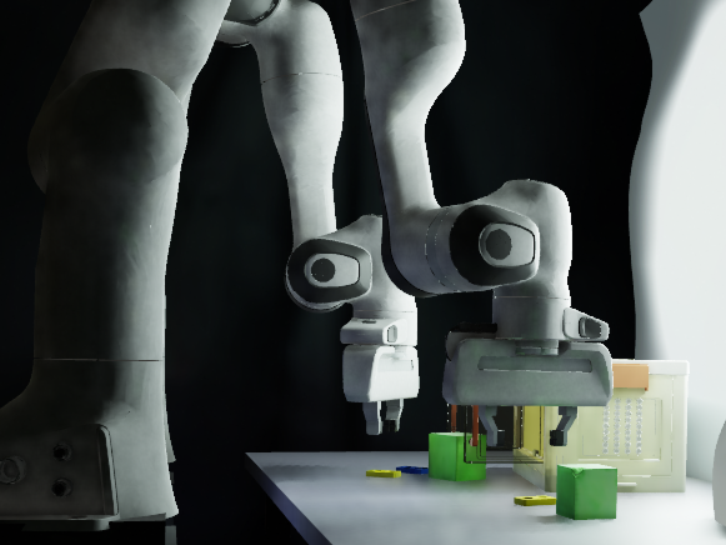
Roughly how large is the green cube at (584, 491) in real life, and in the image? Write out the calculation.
Real size: about 6.7 cm
Edges: (556, 491), (617, 491)
Apparent size = 617 - 556 = 61 px
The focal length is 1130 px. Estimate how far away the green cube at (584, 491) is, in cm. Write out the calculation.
Depth = focal length * real size / apparent size = 1130 * 6.7 / 61 = 124.1 cm
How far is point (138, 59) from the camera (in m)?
1.022
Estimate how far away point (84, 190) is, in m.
0.928
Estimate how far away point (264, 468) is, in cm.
164.7
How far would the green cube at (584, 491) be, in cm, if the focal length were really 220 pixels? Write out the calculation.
Depth = focal length * real size / apparent size = 220 * 6.7 / 61 = 24.2 cm
